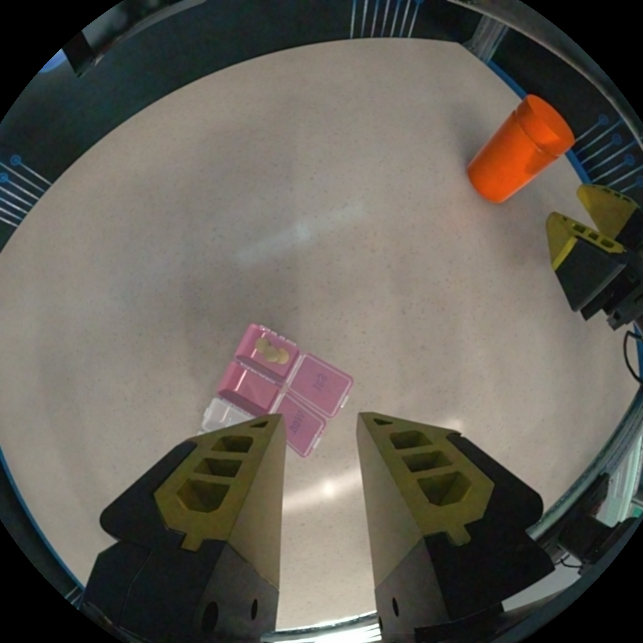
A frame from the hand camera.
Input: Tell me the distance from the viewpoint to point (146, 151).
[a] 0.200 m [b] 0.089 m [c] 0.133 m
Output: a
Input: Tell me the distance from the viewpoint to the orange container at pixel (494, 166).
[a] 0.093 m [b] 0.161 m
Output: b
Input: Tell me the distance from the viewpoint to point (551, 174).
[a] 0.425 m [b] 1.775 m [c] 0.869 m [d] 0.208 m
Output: d
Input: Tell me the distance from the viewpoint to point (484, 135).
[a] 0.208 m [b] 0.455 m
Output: a
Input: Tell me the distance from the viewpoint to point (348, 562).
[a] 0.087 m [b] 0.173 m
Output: b
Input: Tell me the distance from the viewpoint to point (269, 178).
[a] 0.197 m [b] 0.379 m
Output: a
